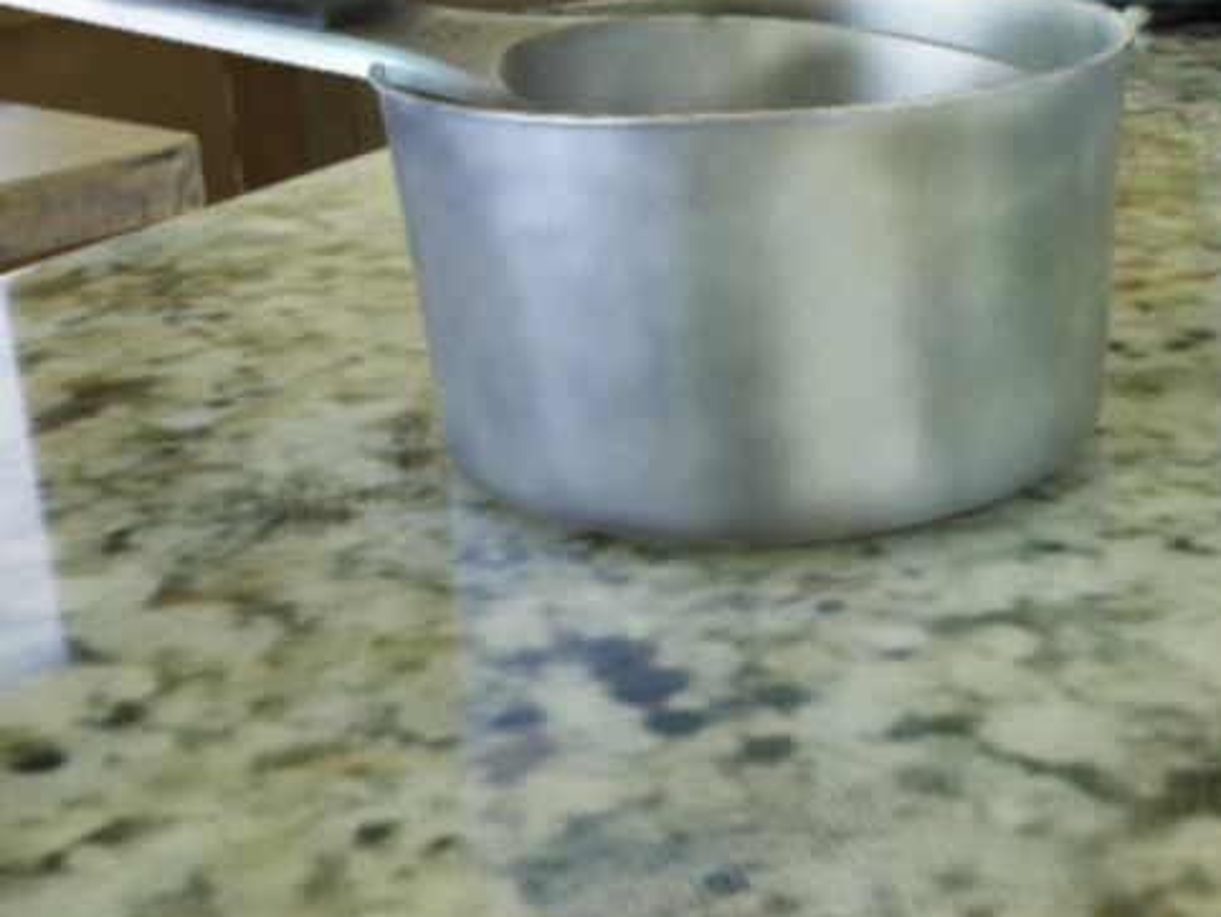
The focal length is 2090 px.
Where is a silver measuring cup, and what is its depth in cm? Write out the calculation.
Location: (702, 411)
Endpoints: (423, 320), (1119, 172)
Size in the image = √((1119 − 423)² + (320 − 172)²) = 712 px
True size ≈ 7.6 cm
Distance = focal length × true size ÷ size in the image = 2090 × 7.6 ÷ 712 = 22.3 cm
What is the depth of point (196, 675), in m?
0.20
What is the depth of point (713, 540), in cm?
21.5
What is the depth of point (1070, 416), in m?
0.23
